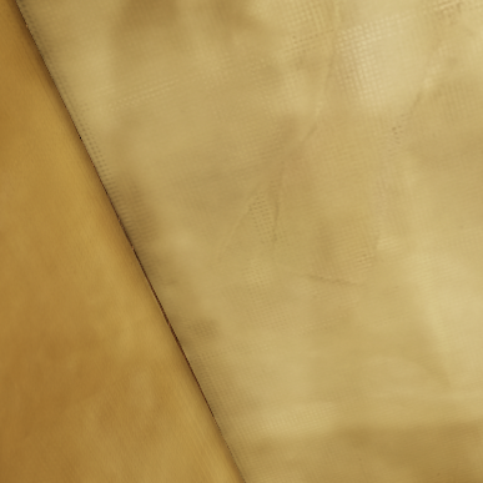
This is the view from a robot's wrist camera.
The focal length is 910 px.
Point (449, 31) lies roughly 125 mm from the fingertips.
The side offset from the fingertips to point (247, 202) works out to 5 mm to the left.
The remaining forward travel before the fingers are even with point (247, 202) is 113 mm.
